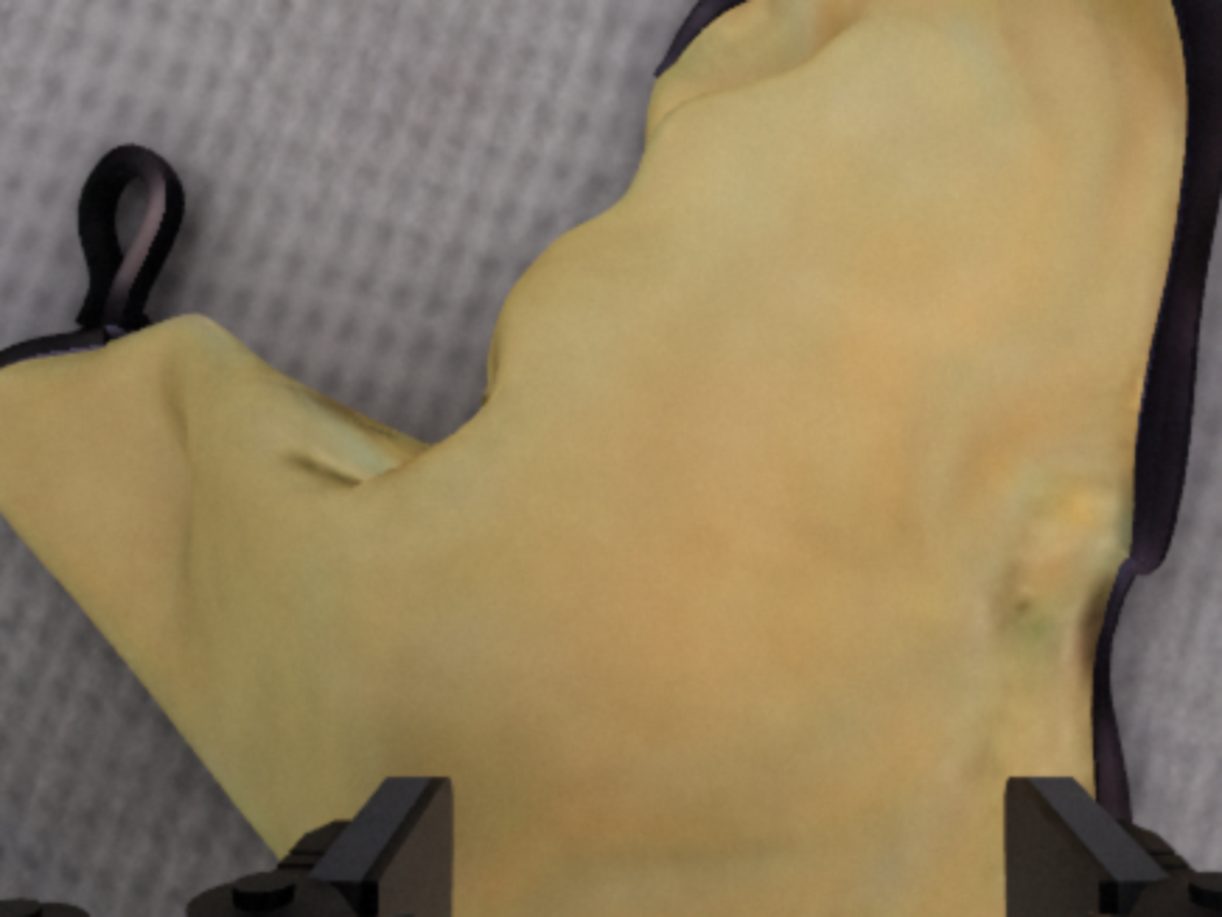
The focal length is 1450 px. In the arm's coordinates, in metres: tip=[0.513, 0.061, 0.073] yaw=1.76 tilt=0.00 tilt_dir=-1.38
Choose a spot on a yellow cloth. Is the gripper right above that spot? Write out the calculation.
Yellow cloth: at (870, 438)
Going straight down, the gripper lands at: (715, 668)
Error right in the image ~ 0.032 m
Error up in the image ~ 0.043 m
Image right, in the arm's axes = (cos(yaw), sin(yaw)) = (cos(1.76), sin(1.76)) = (-0.188, 0.982)
Image up, in the arm's axes = (-sin(yaw), cos(yaw)) = (-0.982, -0.188)
Move = error right * image right + error up * image up = 0.032 * (-0.188, 0.982) + 0.043 * (-0.982, -0.188) = (-0.048, 0.023) m
Target = tip + move = (0.513, 0.061) + (-0.048, 0.023) = (0.465, 0.084) m
Length of the move = sqrt((-0.048)**2 + 0.023**2) = 0.053 m
Lined up (within 0.02 m)? 0.053 >= 0.02, so no
